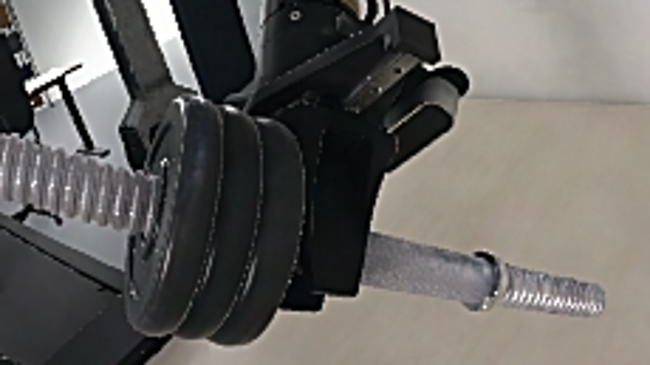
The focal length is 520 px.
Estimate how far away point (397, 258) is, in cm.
23.1
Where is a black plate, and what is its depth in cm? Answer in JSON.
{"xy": [281, 210], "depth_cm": 16.8}
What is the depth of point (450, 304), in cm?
47.1
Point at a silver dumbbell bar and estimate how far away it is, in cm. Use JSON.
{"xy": [442, 273], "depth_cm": 24.6}
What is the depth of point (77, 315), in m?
0.56
